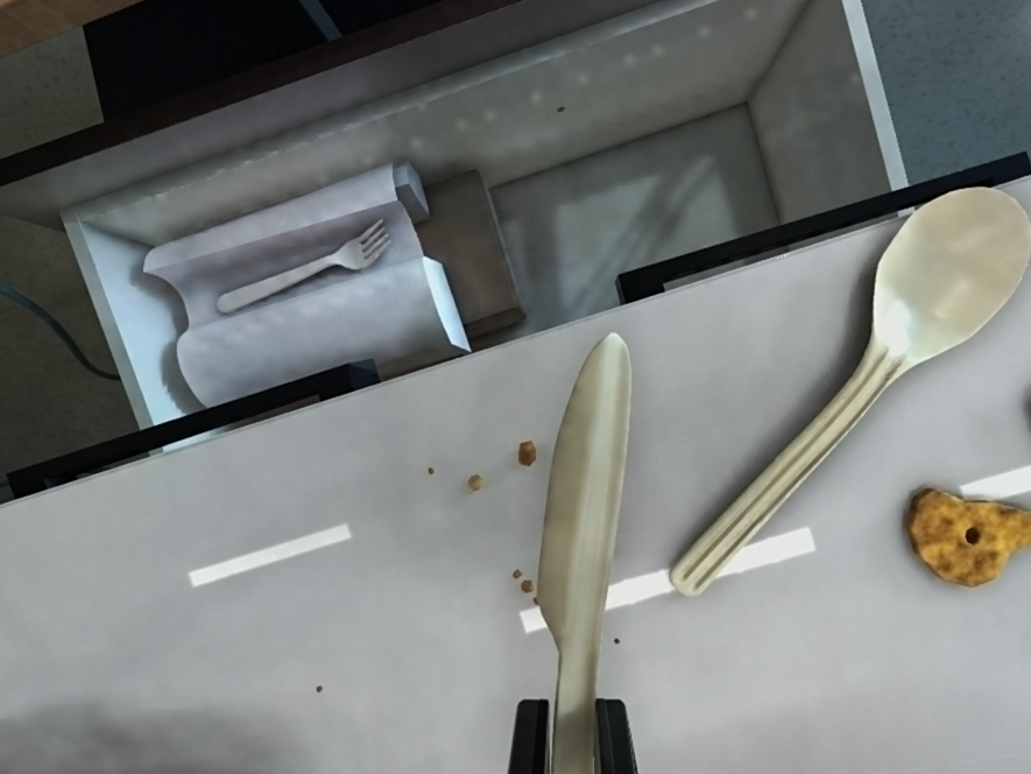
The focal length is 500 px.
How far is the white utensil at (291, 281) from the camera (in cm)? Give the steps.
Actual span ≈ 16.8 cm
Edges: (227, 312), (387, 236)
Span in the image = √((387 - 227)² + (312 - 236)²) = 177 px
Distance = focal length × actual span / span in the image = 500 × 16.8 / 177 = 47.5 cm
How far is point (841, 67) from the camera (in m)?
0.402
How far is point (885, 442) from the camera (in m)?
0.153
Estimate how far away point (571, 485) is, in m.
0.105
